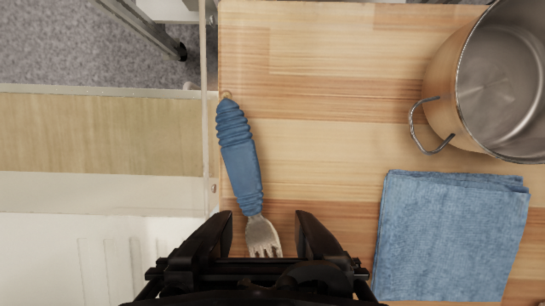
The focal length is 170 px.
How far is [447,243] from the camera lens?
0.131m

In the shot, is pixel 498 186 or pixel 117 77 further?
pixel 117 77

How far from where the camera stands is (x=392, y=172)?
128 millimetres

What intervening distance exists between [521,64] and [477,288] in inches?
6.66

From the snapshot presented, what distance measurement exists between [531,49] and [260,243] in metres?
0.235

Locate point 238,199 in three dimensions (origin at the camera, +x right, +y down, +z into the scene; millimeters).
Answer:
(-24, 32, 121)

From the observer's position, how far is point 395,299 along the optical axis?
0.451 feet

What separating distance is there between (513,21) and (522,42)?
0.055ft

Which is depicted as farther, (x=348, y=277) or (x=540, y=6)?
(x=540, y=6)

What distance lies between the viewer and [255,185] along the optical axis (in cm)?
11.8

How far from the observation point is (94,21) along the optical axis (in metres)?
0.608

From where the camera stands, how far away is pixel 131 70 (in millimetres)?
629

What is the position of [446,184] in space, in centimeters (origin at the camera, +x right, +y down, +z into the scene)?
(12.8, 2.3, 12.7)

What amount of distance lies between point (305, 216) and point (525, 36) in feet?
0.628

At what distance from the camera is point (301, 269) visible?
67 mm

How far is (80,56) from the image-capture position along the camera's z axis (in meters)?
0.623
